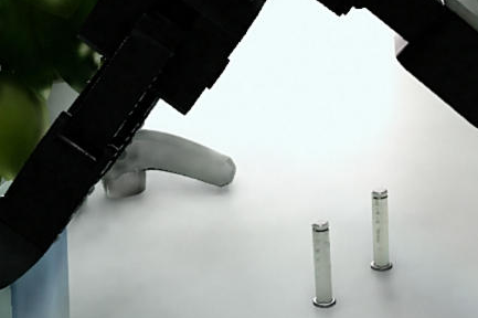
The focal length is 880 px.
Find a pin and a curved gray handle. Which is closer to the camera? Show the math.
Pin: pixel (321, 236), depth ≈ 55.9 cm
Curved gray handle: pixel (160, 158), depth ≈ 79.9 cm
Depths: 55.9 < 79.9
Closer to the camera: pin
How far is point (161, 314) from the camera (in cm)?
59.1
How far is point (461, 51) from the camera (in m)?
0.335
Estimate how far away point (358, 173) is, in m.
0.803
